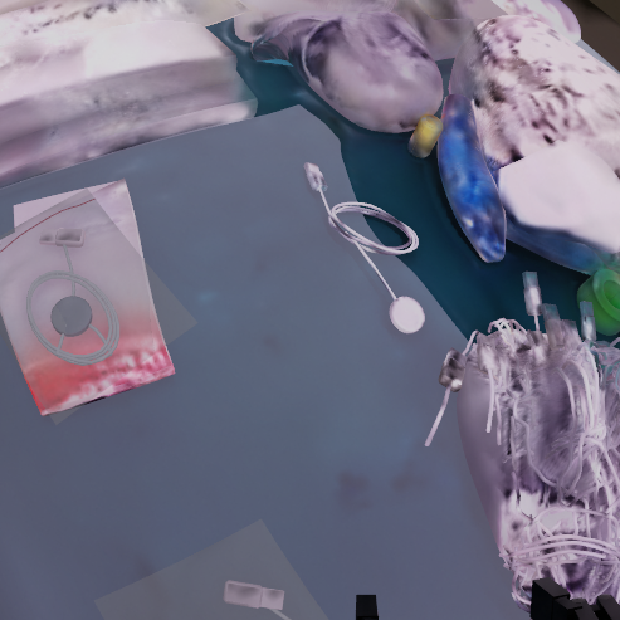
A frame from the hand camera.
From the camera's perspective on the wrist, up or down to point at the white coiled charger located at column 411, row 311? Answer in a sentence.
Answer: Move up in the image.
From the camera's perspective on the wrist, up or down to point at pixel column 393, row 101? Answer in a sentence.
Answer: Move up in the image.
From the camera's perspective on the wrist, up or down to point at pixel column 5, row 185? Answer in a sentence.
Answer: Move up in the image.
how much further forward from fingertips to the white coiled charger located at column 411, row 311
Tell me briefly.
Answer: Close to 6.8 inches.
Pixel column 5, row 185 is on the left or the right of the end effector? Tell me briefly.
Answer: Left, that's it.
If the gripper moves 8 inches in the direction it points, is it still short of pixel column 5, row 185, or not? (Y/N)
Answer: N
